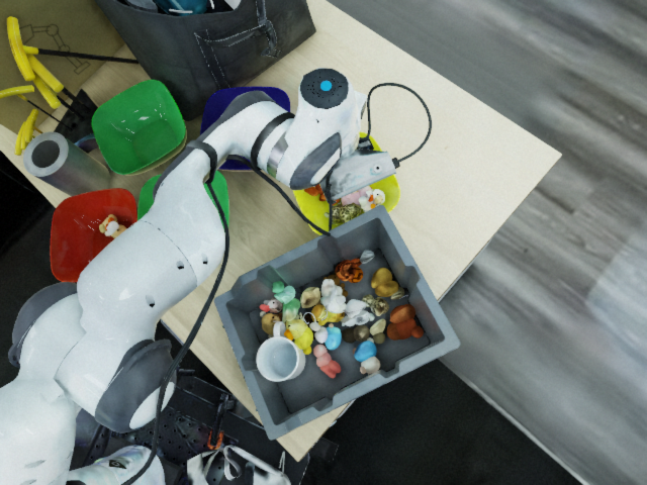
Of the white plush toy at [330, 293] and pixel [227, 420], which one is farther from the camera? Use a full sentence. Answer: Seen from the camera, of pixel [227, 420] and the white plush toy at [330, 293] the further one is pixel [227, 420].
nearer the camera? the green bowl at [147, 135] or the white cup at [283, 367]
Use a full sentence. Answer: Of the two, the green bowl at [147, 135] and the white cup at [283, 367], the one nearest the camera is the white cup.
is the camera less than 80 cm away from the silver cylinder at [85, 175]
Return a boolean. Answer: False
